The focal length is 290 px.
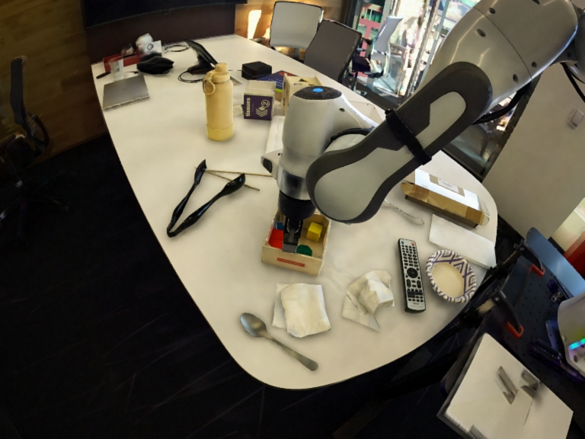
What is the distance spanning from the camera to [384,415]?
1.03m

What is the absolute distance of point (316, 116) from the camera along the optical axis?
14.73 inches

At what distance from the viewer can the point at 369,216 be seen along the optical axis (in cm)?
34.5

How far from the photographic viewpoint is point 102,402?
2.962 feet

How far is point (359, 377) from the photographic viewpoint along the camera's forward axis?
115.6 cm

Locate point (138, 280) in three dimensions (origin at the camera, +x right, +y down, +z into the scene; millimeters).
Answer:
(-807, 321, 1343)

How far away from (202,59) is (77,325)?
1.53 meters

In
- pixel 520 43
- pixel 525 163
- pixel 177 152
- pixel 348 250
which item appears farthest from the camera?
pixel 525 163

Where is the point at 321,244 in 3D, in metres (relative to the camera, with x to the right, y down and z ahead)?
(0.070, 0.059, 0.691)

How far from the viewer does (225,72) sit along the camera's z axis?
2.593 ft

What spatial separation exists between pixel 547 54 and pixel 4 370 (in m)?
2.11

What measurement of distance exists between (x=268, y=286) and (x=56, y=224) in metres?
1.76

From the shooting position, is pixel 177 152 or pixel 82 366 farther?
pixel 82 366

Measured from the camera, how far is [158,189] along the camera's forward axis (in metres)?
0.76

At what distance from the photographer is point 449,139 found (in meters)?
0.26

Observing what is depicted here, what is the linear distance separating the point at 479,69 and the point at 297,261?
0.49 m

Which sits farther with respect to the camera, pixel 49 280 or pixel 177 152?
pixel 49 280
